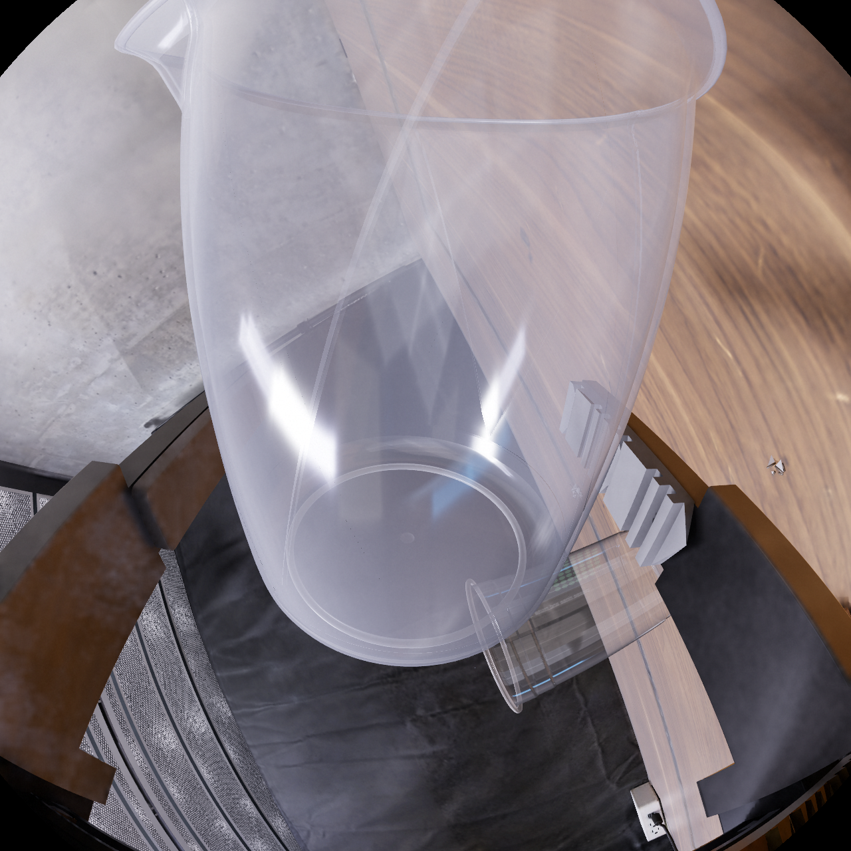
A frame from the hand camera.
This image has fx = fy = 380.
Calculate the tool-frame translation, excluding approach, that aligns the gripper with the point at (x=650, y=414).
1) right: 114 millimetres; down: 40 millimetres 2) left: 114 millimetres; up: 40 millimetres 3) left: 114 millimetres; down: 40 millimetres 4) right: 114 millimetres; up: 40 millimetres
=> 1) right: 114 millimetres; down: 40 millimetres
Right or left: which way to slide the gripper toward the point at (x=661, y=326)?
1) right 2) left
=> 1) right
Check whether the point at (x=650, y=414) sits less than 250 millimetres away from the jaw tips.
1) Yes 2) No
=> 1) Yes
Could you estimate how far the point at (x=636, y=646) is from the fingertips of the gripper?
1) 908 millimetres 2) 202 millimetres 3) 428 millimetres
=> 3) 428 millimetres
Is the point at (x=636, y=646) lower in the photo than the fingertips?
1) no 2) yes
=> 2) yes
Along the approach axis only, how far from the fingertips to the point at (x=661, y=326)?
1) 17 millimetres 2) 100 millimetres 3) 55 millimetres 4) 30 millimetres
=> 3) 55 millimetres
